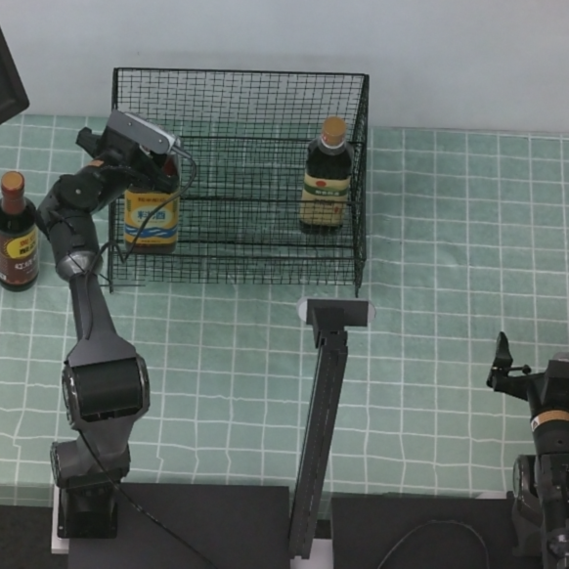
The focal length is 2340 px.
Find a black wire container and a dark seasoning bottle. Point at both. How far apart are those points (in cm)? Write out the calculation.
Black wire container: at (358, 276), depth ~ 326.2 cm
Dark seasoning bottle: at (336, 161), depth ~ 317.6 cm
Gap across the image ~ 16.2 cm
Depth gap = 326.2 - 317.6 = 8.6 cm
Total distance = sqrt(gap across the image**2 + depth gap**2) = sqrt(16.2**2 + 8.6**2) = 18.3 cm
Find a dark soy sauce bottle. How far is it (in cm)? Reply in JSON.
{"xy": [11, 274], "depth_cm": 326.7}
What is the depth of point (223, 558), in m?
3.061
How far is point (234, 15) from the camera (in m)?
3.269
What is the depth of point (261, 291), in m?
3.325
